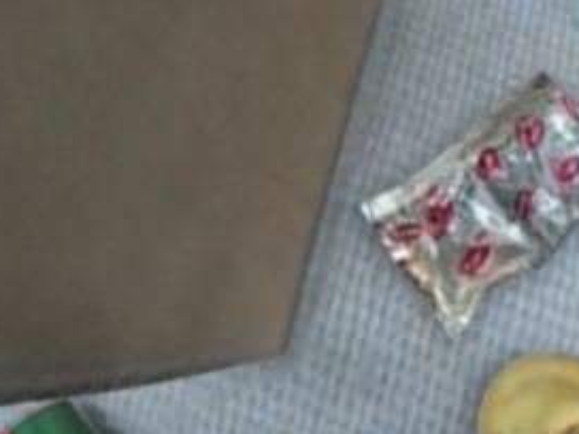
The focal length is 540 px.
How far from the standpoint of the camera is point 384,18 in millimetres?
342

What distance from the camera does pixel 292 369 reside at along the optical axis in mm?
298

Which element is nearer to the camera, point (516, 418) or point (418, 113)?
point (516, 418)

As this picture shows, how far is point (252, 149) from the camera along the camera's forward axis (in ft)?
0.65

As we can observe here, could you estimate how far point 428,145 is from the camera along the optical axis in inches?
12.34

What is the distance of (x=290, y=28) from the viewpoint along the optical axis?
203 mm

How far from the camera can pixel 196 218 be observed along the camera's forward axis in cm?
16.9

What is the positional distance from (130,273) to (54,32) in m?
0.07

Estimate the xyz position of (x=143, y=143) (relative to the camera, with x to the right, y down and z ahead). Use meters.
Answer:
(-0.039, -0.019, 0.139)

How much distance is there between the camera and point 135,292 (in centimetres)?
14.4

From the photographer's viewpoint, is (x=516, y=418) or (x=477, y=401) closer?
(x=516, y=418)

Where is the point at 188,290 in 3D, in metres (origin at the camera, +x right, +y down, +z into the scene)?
(-0.033, 0.023, 0.171)

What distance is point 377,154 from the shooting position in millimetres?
319

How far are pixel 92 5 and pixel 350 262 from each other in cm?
22.3

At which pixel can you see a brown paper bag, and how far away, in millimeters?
[145,20], 130 millimeters

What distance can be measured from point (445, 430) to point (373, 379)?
0.164 feet

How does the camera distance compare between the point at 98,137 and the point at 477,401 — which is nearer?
the point at 98,137

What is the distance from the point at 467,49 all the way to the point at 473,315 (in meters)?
0.17
